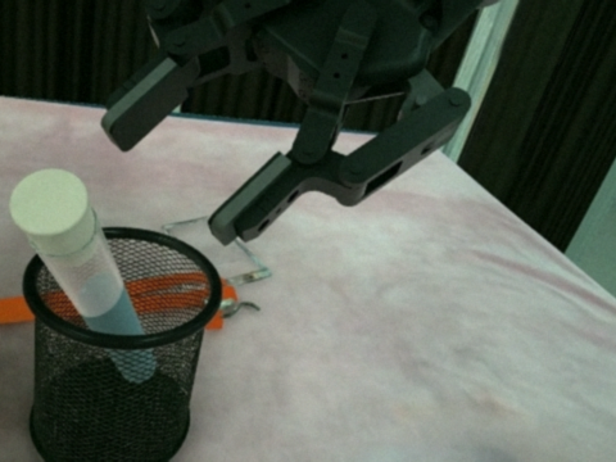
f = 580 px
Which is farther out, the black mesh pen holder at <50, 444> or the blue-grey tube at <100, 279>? The black mesh pen holder
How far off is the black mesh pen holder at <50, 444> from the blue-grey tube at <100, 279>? Roughly 13.8cm
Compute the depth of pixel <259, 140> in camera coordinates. Roughly 70.4cm
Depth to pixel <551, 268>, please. Roughly 60.0cm
